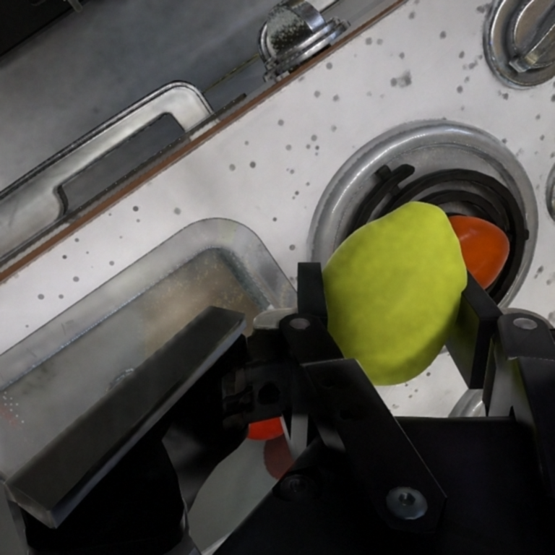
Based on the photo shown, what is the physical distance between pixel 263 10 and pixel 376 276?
0.729 m

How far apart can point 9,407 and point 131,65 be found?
55.1 centimetres

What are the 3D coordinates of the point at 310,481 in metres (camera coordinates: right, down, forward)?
(0.005, 0.032, 0.082)

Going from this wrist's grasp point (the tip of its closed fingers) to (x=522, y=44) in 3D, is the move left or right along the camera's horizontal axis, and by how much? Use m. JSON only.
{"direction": "right", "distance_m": 0.089}

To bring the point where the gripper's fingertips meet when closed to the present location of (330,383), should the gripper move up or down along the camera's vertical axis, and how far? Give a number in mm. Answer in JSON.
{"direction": "down", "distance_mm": 17}

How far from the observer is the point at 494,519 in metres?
0.074

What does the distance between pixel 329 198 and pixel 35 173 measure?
0.215 metres

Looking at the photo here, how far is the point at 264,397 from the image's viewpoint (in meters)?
0.125

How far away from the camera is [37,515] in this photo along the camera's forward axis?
72 mm

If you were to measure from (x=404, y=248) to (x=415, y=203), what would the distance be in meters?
0.017

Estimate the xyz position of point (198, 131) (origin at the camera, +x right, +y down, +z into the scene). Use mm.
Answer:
(-50, -93, 338)

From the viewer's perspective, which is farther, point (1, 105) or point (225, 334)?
point (1, 105)

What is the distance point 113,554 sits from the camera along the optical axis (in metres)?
0.074

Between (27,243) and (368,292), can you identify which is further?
(27,243)

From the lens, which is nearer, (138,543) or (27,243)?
(138,543)

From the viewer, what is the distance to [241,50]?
76.6 cm

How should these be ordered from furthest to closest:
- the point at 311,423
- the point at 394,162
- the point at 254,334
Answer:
the point at 394,162 > the point at 254,334 > the point at 311,423

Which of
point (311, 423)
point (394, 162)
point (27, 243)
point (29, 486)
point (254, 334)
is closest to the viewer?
point (29, 486)

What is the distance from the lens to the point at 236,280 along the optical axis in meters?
0.350

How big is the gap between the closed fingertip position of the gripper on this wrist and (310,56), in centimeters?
16.0

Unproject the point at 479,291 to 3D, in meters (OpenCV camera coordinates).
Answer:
(0.054, 0.004, 0.141)

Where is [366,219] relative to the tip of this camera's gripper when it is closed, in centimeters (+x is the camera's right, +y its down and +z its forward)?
(1.3, -3.1, 9.7)

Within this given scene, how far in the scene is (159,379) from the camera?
96 mm

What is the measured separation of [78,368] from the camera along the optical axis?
0.344 metres

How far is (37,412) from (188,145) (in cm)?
20.9

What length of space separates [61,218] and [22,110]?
46.0 cm

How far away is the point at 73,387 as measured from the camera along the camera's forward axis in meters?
0.348
